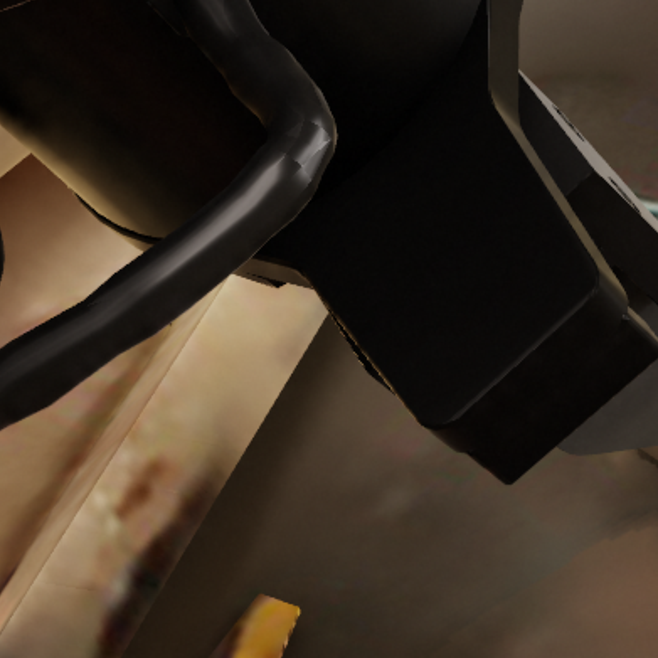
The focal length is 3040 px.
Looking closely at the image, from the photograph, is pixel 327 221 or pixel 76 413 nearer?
pixel 327 221

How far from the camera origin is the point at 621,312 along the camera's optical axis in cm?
33.2

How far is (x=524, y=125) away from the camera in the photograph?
0.366 metres

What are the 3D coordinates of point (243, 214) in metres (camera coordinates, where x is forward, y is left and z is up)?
(0.302, 0.009, 0.011)

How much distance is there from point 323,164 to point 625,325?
4.5 cm

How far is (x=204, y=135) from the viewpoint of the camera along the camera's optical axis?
345 mm

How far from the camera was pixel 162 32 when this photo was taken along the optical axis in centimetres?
33.2

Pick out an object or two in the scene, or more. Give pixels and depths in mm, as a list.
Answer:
- small yellow scrap [268, 631]: 555 mm

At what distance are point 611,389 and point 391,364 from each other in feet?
0.081

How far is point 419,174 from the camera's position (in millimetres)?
349

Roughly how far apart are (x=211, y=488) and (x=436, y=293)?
0.219m

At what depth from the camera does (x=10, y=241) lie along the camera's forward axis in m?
0.619

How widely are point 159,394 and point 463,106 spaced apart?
0.215 m

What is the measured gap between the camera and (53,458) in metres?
0.568

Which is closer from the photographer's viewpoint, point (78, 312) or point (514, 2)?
point (78, 312)

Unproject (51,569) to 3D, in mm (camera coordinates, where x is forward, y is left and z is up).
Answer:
(528, 48, -42)

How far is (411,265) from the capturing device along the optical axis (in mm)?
344

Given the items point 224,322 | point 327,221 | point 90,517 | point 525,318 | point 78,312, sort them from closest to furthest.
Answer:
point 78,312
point 525,318
point 327,221
point 90,517
point 224,322
